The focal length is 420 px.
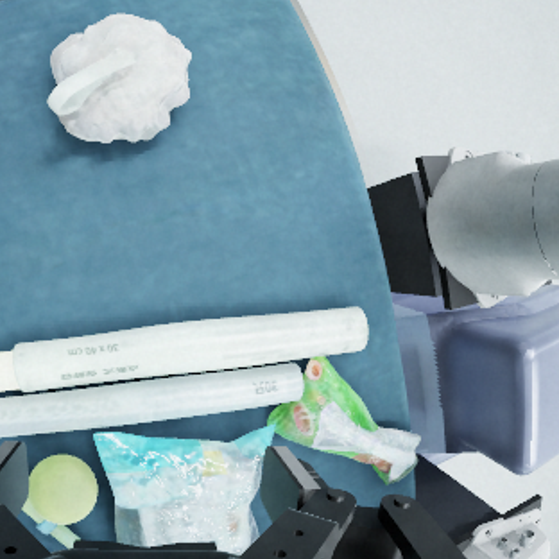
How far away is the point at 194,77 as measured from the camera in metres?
0.390

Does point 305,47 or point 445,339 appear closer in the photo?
point 305,47

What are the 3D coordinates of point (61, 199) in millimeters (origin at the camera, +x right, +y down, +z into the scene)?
(-192, -82, 351)

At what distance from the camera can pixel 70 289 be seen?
1.156ft

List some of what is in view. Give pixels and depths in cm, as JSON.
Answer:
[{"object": "long white roll", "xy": [108, 361], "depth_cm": 32.9}, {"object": "loofah", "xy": [122, 56], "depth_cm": 28.9}, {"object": "yellow green ball", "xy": [65, 504], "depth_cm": 28.5}]

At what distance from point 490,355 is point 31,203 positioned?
58.5 cm

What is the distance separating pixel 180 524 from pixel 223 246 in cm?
26.3

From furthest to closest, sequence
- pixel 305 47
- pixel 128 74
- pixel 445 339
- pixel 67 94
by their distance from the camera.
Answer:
1. pixel 445 339
2. pixel 305 47
3. pixel 128 74
4. pixel 67 94

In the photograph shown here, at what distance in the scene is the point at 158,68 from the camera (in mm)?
313

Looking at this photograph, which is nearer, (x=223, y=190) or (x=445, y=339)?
(x=223, y=190)

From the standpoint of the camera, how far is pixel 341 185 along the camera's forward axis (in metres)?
0.433

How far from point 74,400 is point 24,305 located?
0.339 ft

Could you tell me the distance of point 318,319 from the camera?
0.391 meters

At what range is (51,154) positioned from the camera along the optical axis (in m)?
0.348

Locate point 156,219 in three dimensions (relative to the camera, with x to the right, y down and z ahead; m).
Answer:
(-0.109, -0.057, 0.377)

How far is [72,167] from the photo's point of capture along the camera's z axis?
35.4 centimetres

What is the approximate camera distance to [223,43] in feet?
1.311

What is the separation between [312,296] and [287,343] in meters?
0.066
